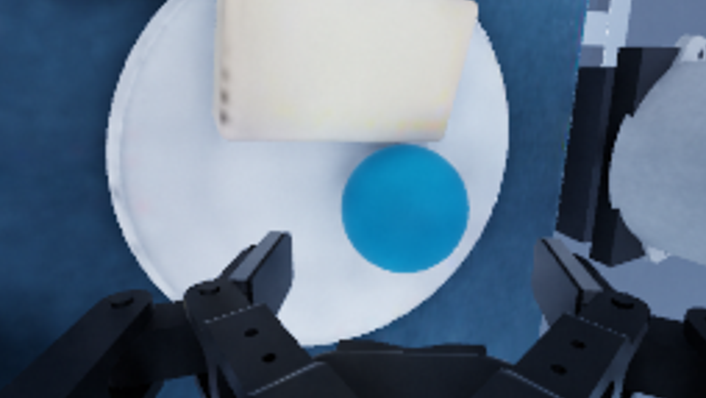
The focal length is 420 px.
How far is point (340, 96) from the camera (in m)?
0.172
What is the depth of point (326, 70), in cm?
16.5
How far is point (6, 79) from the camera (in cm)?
15.3
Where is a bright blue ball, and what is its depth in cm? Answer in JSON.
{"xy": [423, 199], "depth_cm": 17.8}
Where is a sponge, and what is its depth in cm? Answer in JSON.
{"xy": [296, 18], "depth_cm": 15.1}
